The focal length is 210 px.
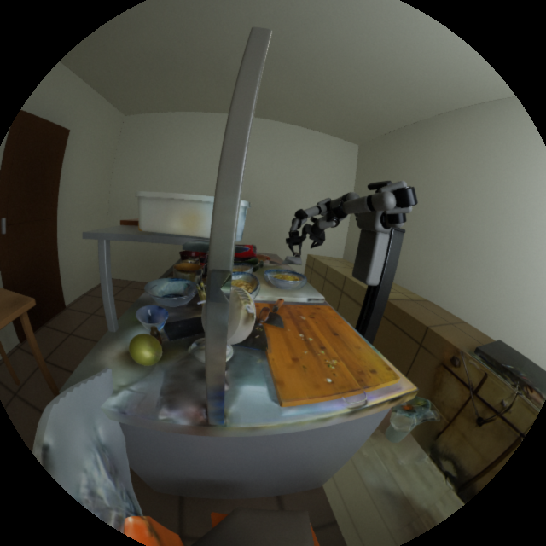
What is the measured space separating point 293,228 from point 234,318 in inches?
33.14

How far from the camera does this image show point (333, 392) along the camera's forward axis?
39.0 centimetres

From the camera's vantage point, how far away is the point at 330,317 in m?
0.774

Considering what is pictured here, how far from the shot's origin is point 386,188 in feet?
1.994

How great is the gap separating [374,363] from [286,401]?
297 mm

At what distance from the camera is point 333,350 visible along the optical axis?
559 millimetres

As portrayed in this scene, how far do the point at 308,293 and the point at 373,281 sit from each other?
13.74 inches

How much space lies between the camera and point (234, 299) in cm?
44.7

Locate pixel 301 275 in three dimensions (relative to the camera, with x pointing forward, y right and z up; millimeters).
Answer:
(1082, 150, -16)

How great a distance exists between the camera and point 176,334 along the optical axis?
53.8cm

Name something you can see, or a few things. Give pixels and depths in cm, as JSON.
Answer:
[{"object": "wooden cutting board", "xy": [350, 368], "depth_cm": 47.9}, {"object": "white tub", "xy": [159, 209], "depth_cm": 41.6}, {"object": "yellow-green fruit", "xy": [142, 350], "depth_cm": 36.2}]

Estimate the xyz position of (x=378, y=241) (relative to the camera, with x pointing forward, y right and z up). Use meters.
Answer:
(0.931, 0.523, 0.159)

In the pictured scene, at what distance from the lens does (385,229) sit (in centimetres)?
90.6

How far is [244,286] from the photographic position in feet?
2.718

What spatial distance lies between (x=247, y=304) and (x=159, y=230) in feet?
0.899

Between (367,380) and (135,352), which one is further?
(367,380)

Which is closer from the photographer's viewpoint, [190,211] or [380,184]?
[190,211]

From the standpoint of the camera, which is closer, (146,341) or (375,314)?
(146,341)
